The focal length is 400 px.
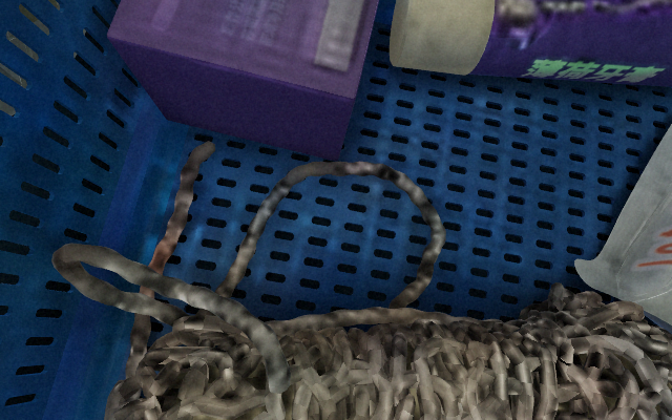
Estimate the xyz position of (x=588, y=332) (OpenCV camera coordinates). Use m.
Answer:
(0.072, 0.035, 0.112)

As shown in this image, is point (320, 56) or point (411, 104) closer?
point (320, 56)

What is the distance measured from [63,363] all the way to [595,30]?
0.199 metres

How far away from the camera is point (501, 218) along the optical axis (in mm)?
149

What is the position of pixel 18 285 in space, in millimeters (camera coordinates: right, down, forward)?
(-80, 19, 100)

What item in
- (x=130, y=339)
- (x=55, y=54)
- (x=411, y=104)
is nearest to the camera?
(x=55, y=54)

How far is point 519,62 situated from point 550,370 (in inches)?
4.03

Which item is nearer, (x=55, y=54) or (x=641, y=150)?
(x=55, y=54)

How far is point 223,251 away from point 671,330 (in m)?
0.151

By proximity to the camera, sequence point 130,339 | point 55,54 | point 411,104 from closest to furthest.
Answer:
point 55,54 < point 130,339 < point 411,104

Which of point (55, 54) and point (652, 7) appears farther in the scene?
point (652, 7)

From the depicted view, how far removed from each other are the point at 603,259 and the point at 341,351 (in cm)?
10.4

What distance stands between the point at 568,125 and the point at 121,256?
168mm

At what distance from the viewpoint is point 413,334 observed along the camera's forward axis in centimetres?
11.3

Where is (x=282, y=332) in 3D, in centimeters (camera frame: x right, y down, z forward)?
(-1.6, 3.7, 12.1)

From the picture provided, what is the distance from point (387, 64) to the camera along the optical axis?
0.160m

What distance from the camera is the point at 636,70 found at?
14.6cm

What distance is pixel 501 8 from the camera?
0.435 feet

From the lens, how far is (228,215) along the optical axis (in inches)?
5.49

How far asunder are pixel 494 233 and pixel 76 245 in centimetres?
13.3

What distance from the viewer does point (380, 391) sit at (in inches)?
3.87

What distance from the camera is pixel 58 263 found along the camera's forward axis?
100mm

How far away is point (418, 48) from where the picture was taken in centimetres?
13.7
